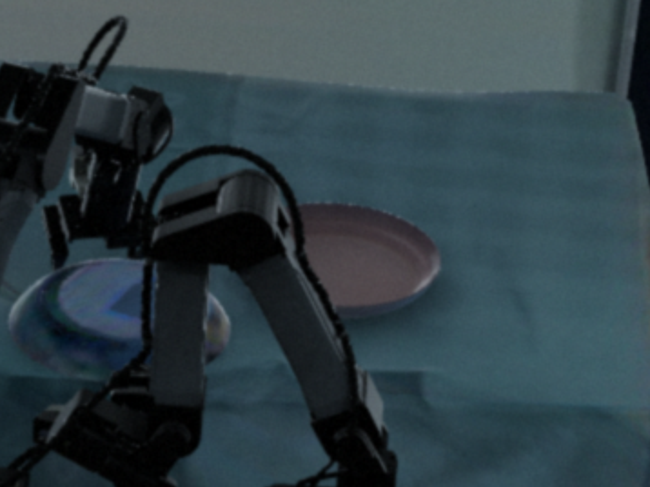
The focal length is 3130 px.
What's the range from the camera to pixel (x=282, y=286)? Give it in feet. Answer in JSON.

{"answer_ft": 10.3}

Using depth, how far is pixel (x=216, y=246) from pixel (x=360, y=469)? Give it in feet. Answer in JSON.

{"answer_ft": 1.0}

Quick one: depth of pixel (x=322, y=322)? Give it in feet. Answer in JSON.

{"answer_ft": 10.4}

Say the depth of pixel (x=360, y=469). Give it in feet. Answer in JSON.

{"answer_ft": 10.6}

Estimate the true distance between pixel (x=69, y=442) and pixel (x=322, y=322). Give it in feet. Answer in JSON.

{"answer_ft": 1.0}

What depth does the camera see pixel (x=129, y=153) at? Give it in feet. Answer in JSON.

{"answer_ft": 11.6}

